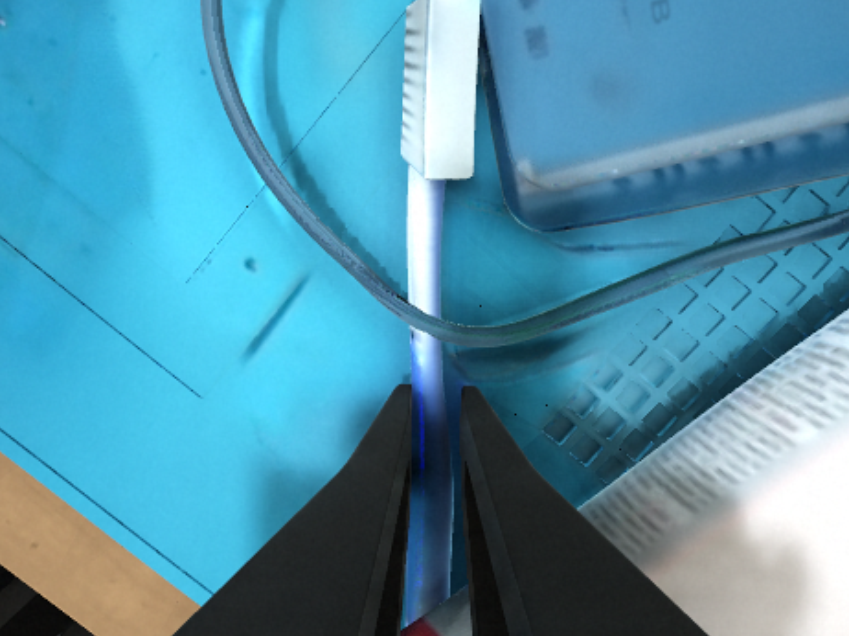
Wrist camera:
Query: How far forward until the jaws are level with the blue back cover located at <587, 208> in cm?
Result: roughly 1.4 centimetres
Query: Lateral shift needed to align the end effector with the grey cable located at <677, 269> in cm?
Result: right 4.9 centimetres
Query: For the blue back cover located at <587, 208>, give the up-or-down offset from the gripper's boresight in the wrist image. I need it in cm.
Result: up 4.1 centimetres
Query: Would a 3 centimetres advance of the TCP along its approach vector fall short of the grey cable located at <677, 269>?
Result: no
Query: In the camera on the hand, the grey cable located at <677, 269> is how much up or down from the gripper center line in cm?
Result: up 2.8 centimetres
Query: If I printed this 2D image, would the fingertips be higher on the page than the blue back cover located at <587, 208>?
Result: no
